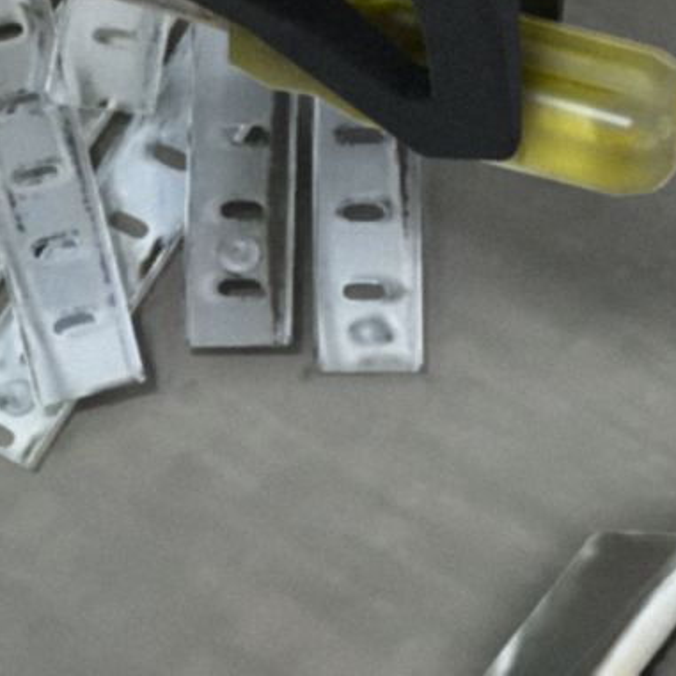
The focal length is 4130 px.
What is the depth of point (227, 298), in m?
0.612
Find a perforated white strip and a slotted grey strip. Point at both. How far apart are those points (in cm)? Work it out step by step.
Perforated white strip: at (355, 338), depth ≈ 61.2 cm
Slotted grey strip: at (125, 70), depth ≈ 62.8 cm
Gap in the image plane ≈ 5.4 cm
Depth gap = 62.8 - 61.2 = 1.6 cm
Total distance = √(gap in the image plane² + depth gap²) = √(5.4² + 1.6²) = 5.6 cm
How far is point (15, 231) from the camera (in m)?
0.618
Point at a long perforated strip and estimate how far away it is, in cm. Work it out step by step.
Pixel: (258, 169)
Edge pixels: (186, 183), (294, 186)
Size in the image = √((294 - 186)² + (186 - 183)²) = 108 px
Actual size ≈ 1.6 cm
Depth = focal length · actual size / size in the image = 4130 · 1.6 / 108 = 61.2 cm
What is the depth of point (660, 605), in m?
0.582
